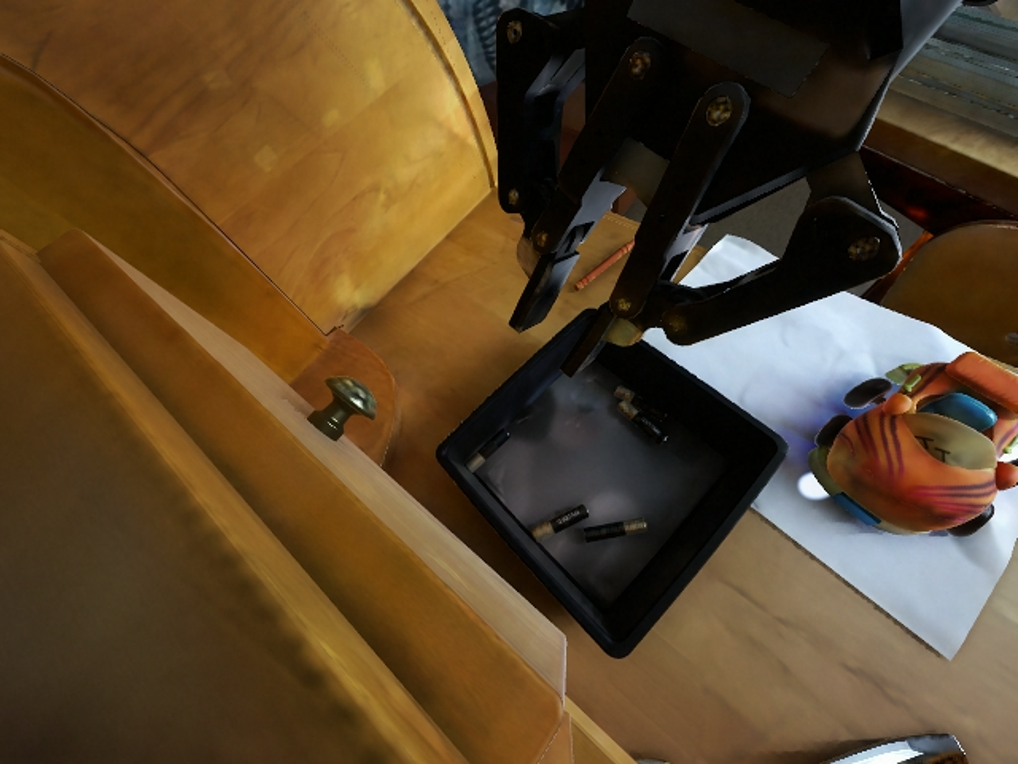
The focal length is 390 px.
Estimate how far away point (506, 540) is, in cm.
24.7
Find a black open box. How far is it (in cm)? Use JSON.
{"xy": [716, 486], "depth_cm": 28.5}
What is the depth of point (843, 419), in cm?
27.3
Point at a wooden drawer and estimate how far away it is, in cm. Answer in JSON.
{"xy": [380, 569], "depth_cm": 7.3}
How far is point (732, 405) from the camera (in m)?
0.26
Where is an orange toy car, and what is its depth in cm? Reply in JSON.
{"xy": [924, 449], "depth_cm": 23.5}
